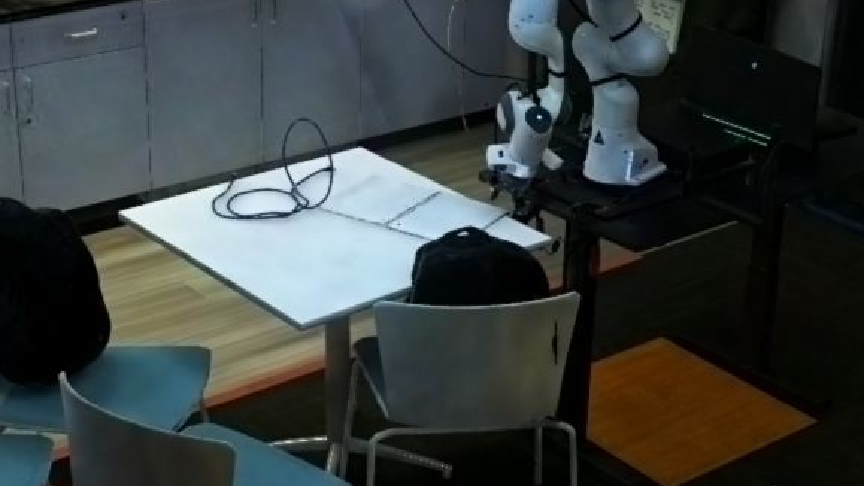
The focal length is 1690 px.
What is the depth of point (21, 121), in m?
5.41
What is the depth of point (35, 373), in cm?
383.1
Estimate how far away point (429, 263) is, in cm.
363.3
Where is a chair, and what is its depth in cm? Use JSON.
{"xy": [121, 473], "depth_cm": 322.3}
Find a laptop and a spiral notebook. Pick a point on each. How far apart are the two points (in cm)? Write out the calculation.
Laptop: pixel (773, 88), depth ≈ 437.8 cm
Spiral notebook: pixel (364, 200), depth ≈ 427.9 cm
Difference in the image plane ≈ 109.6 cm
Depth difference = 437.8 - 427.9 = 9.9 cm
Straight-line distance = sqrt(difference in the image plane^2 + depth difference^2) = sqrt(109.6^2 + 9.9^2) = 110.0 cm
